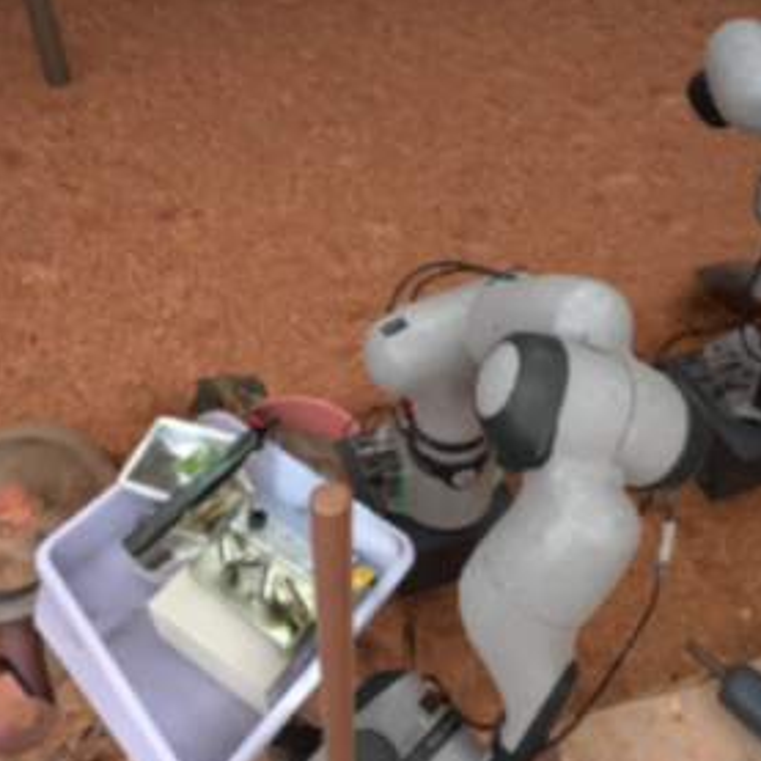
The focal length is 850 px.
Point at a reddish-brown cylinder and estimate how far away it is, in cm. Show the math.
Location: (9, 726)
Edge pixels: (4, 626), (25, 752)
Apparent size = √((25 − 4)² + (752 − 626)²) = 128 px
Real size ≈ 17.7 cm
Distance = focal length × real size / apparent size = 850 × 17.7 / 128 = 117.5 cm
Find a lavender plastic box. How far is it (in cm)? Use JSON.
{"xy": [166, 729], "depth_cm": 84.7}
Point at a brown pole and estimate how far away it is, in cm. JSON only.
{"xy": [333, 537], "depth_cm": 36.7}
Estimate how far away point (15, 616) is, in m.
1.262
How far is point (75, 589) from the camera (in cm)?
95.6
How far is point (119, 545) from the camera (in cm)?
99.8
